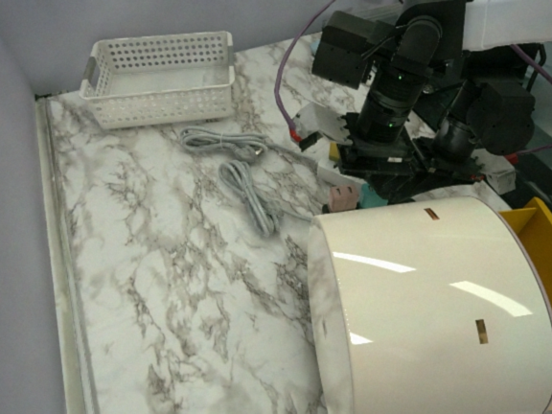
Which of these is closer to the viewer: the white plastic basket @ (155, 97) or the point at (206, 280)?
The point at (206, 280).
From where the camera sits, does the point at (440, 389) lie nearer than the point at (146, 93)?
Yes.
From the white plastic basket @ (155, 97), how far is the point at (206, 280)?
0.384 meters.
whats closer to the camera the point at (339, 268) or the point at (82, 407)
The point at (339, 268).
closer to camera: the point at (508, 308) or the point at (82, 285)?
The point at (508, 308).
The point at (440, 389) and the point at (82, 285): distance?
0.519 meters.
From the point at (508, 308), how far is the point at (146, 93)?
0.688 meters.
